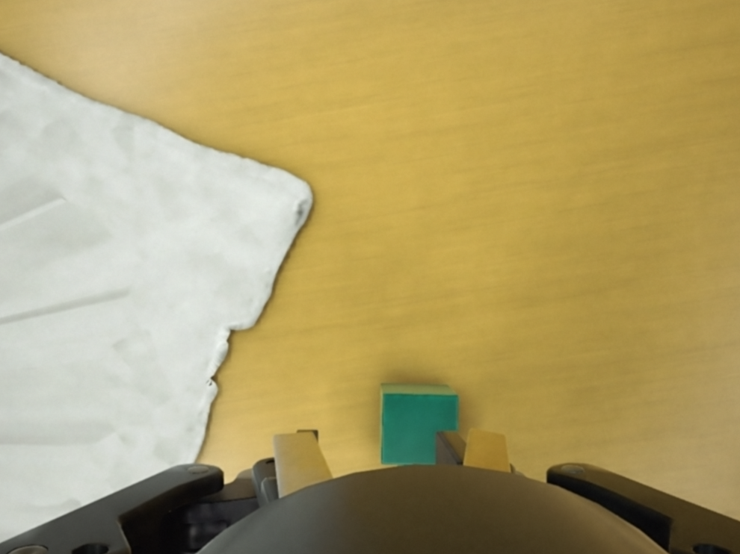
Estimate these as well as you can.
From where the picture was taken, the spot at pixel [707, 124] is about 10.4 inches away.
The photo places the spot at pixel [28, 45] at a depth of 10.2 inches.
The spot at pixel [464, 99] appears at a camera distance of 10.3 inches.
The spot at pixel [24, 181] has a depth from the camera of 10.0 inches.
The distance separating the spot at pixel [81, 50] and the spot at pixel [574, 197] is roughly 8.7 inches.
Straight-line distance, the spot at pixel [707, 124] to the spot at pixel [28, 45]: 11.5 inches.
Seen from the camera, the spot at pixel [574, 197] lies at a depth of 10.3 inches.
